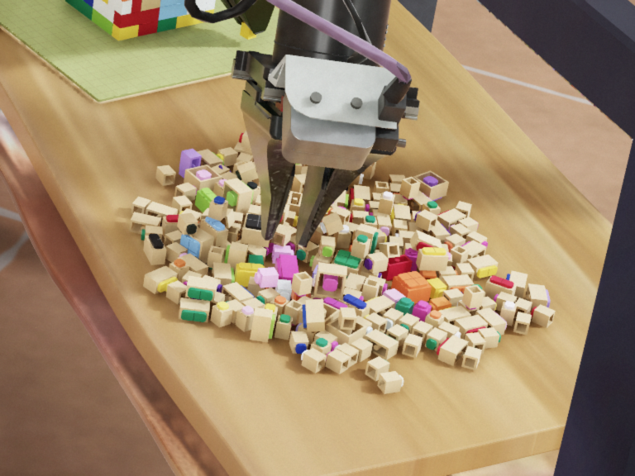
Query: Depth to the spot at (422, 53), please. Answer in m. A rough figure will do. Return JSON.
Result: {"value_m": 1.5}
Query: I'd like to know the distance between the beige brick @ (423, 220) and the spot at (141, 137). Answer in m. A rough figure will do. Return JSON.
Result: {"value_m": 0.2}
Query: How far is the spot at (204, 110) from the spot at (338, 448)? Answer in m. A rough figure will do. Return JSON.
Result: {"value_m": 0.4}
Query: What's farther from the viewpoint: the spot at (338, 448) or the spot at (141, 137)? Return JSON.
Result: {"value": "spot at (141, 137)"}
Query: Depth estimate for the spot at (448, 183), please. Answer in m. A rough figure will do. Return JSON.
Result: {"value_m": 1.3}
Query: Say the depth of the beige brick @ (423, 220). Answer in m. A rough figure will do. Return JSON.
Result: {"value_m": 1.3}
Query: the spot at (372, 125) further than 0.5 m from cam
Return JSON.
Result: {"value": true}
